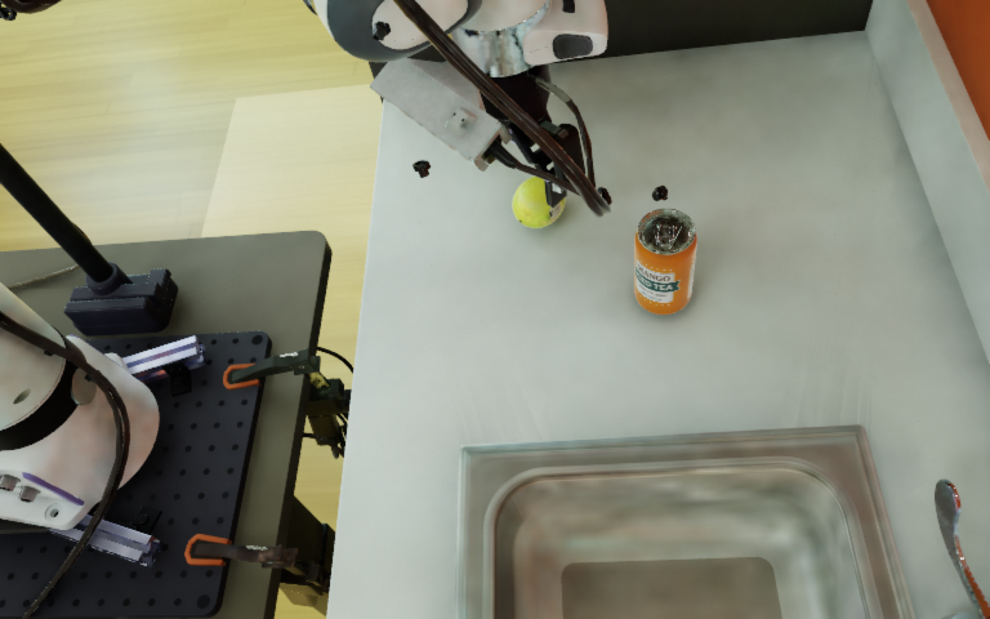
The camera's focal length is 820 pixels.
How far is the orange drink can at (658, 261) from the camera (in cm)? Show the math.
Physical span ≈ 5.5 cm
Edge pixels: (634, 261), (694, 261)
Span in the image = 694 - 634 = 60 px
Distance from the camera = focal length · physical span / span in the image = 820 · 5.5 / 60 = 75.2 cm
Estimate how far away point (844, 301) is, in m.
0.804
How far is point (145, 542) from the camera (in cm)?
76.9
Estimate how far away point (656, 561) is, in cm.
80.4
